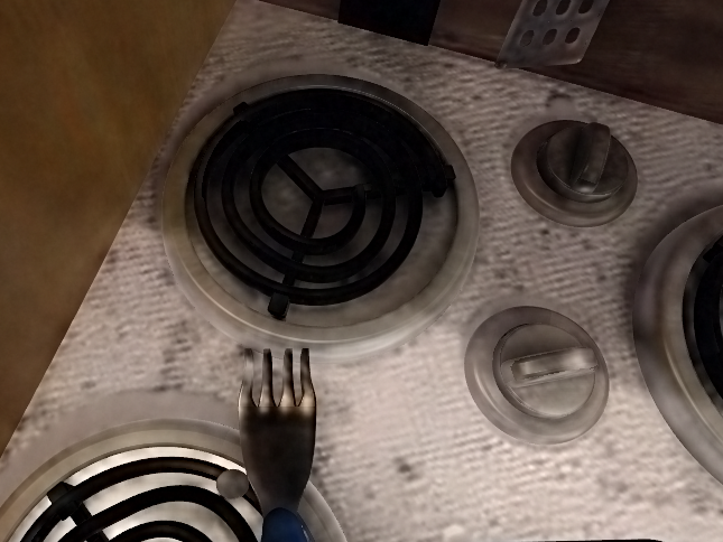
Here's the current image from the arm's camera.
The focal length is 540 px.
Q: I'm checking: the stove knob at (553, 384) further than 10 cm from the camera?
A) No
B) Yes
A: B
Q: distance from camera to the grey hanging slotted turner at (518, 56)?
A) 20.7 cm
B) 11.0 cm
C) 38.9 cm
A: A
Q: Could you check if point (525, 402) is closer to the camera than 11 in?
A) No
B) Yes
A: B
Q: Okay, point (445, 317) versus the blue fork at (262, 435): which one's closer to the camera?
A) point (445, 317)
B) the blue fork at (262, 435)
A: B
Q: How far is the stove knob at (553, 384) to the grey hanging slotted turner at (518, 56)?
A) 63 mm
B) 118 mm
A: B
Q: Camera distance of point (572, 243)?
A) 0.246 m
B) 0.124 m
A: A
